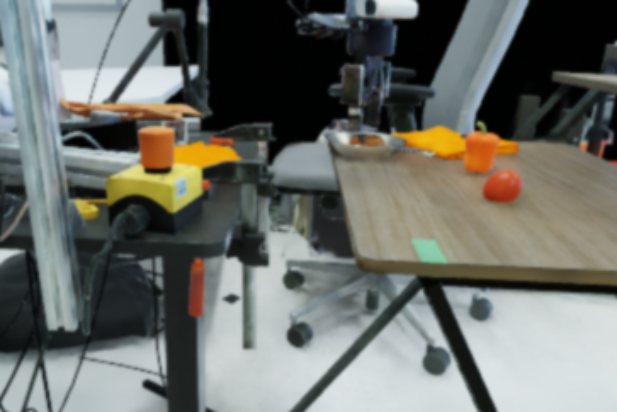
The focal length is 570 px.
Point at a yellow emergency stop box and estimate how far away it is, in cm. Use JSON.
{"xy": [174, 191], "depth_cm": 56.5}
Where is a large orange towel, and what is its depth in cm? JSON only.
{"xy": [164, 111], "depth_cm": 95.7}
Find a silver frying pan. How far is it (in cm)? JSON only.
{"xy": [357, 150], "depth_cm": 92.7}
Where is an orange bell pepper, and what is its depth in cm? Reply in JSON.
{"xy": [483, 162], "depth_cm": 83.8}
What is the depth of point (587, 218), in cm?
65.2
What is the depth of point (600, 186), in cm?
78.7
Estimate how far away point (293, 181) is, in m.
1.553
